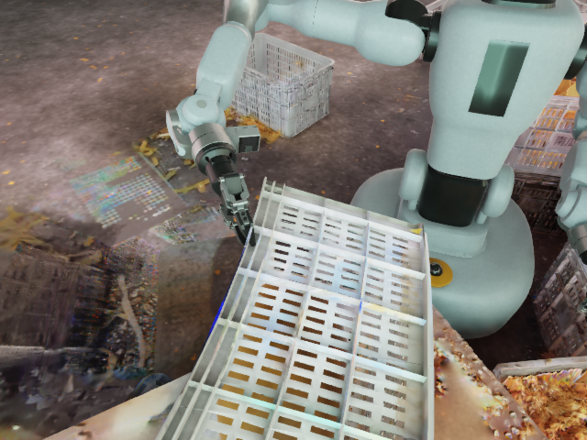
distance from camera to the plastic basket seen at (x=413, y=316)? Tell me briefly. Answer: Maybe 0.556 m.
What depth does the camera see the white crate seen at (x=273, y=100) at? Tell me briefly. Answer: Depth: 1.916 m.
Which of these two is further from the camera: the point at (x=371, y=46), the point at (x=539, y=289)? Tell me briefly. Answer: Looks like the point at (x=539, y=289).
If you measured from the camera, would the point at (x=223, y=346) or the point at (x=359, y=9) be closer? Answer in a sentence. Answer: It's the point at (x=223, y=346).
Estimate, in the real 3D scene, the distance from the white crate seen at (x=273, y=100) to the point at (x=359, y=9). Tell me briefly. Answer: Somewhere around 1.081 m.
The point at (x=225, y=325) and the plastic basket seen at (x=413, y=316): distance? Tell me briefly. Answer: Straight line: 0.251 m.
